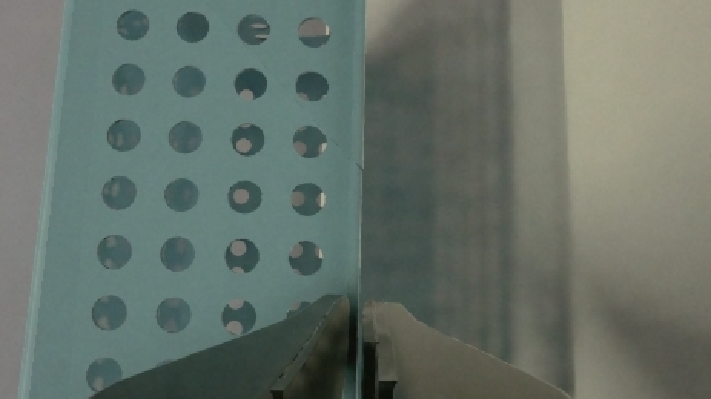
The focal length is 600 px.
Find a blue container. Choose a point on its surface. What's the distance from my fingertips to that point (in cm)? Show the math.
Where the fingertips would meet: at (356, 360), depth ~ 14.6 cm
Blue container: at (174, 187), depth ~ 26.9 cm
Forward = object depth - fingertip depth = 26.9 - 14.6 = 12.3 cm
Right of the fingertips ~ -9.0 cm
Down from the fingertips ~ -3.6 cm
Straight-line distance = sqrt(forward**2 + right**2 + down**2) = sqrt(12.3**2 + (-9.0)**2 + (-3.6)**2) = 15.7 cm
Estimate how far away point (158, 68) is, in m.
0.157
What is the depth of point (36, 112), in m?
0.378
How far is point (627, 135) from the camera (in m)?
0.151
